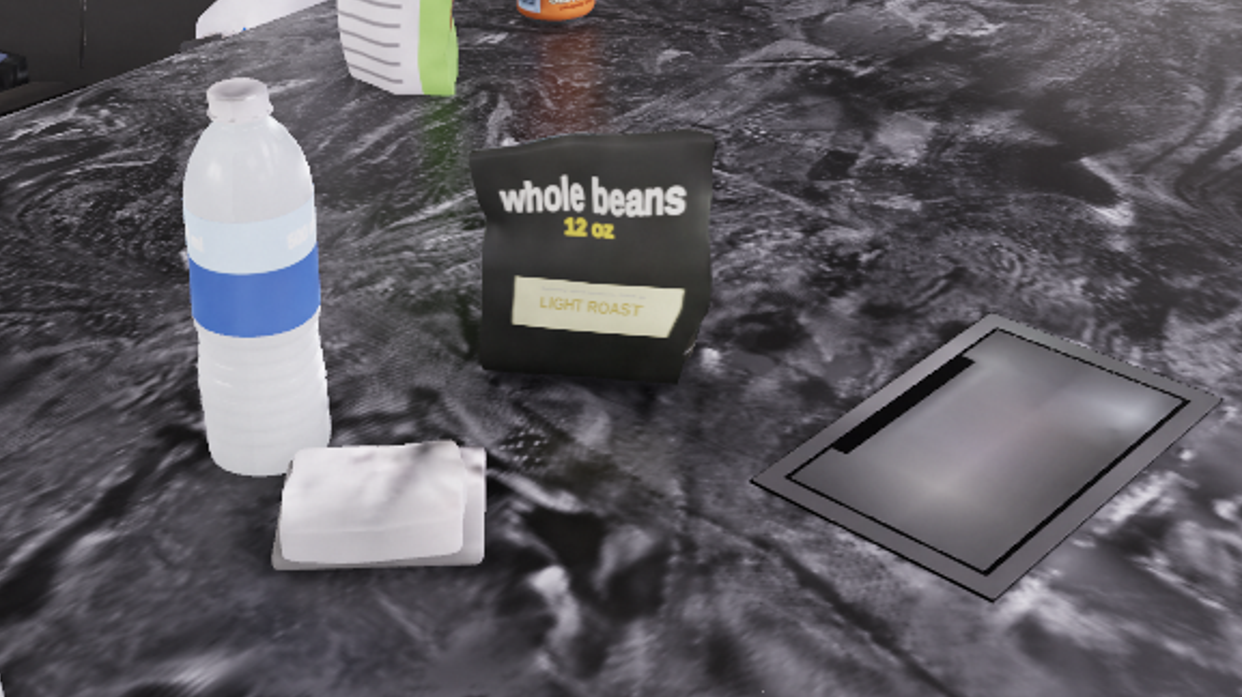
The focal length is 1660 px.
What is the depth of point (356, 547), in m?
0.78
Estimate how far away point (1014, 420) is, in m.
0.86
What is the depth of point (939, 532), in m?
0.79
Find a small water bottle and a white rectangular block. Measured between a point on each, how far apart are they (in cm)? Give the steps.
Small water bottle: at (270, 388), depth ≈ 83.2 cm
White rectangular block: at (345, 525), depth ≈ 77.7 cm
Difference across the image ≈ 7.2 cm
Depth difference = 83.2 - 77.7 = 5.5 cm
Distance = √(difference across the image² + depth difference²) = √(7.2² + 5.5²) = 9.1 cm
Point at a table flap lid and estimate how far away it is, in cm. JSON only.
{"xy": [1006, 414], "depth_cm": 87.1}
